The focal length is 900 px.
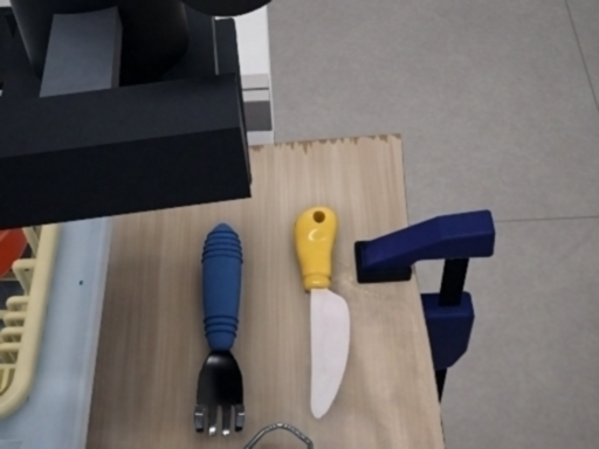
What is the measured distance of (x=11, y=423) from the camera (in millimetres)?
401

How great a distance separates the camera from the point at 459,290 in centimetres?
56.5

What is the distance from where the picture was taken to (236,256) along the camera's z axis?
530mm

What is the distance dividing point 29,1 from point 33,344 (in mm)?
187

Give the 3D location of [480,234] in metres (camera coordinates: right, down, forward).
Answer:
(0.101, 0.006, 0.505)

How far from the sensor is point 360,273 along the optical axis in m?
0.527

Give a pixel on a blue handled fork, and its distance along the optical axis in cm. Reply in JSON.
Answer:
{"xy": [221, 373], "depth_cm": 50.0}

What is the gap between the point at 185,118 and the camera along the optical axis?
23.8 cm

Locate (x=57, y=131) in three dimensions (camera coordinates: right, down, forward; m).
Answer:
(-0.064, -0.025, 0.238)

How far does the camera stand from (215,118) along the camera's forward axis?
0.237 m

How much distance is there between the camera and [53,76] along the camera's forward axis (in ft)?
0.847

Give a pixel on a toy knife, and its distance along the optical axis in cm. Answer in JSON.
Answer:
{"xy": [314, 248], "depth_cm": 53.7}

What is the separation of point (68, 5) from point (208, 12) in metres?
0.076

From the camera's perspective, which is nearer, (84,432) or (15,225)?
(15,225)

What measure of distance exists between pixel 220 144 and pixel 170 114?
0.016 meters

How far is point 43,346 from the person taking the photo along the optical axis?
1.389 ft

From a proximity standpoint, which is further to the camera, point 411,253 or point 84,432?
point 411,253

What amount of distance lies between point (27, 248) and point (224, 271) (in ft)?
0.378

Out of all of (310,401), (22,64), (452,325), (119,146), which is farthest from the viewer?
(452,325)
